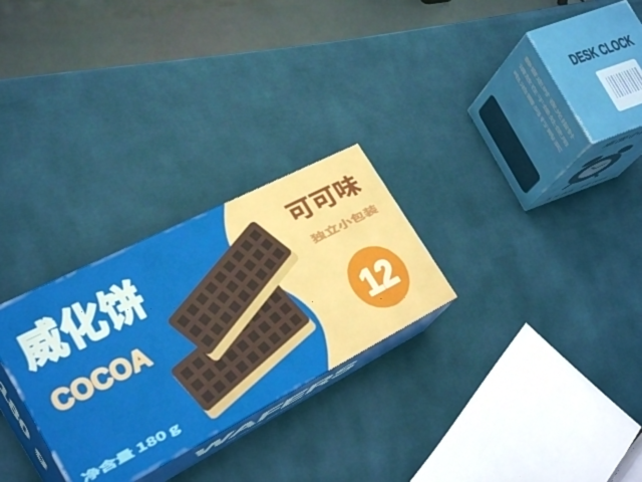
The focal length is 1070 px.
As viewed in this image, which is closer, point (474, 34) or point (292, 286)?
point (292, 286)

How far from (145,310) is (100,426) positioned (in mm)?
57

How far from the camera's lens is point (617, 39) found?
22.94 inches

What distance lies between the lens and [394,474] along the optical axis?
53.9 cm

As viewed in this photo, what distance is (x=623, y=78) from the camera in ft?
1.879

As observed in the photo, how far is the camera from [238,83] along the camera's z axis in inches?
23.87

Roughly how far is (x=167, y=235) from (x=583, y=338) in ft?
0.810

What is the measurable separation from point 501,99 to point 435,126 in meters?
0.044

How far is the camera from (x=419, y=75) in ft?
2.108

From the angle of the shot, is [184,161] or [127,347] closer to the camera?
[127,347]

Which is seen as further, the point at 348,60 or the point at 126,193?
the point at 348,60

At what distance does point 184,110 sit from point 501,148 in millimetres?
184

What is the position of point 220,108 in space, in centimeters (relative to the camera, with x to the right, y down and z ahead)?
(-5.6, -7.4, 59.7)

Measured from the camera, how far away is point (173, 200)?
567 mm

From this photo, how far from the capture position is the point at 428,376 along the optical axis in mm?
566

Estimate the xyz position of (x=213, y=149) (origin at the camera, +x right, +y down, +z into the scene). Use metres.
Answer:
(-0.059, -0.050, 0.585)

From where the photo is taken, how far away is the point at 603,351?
1.968ft
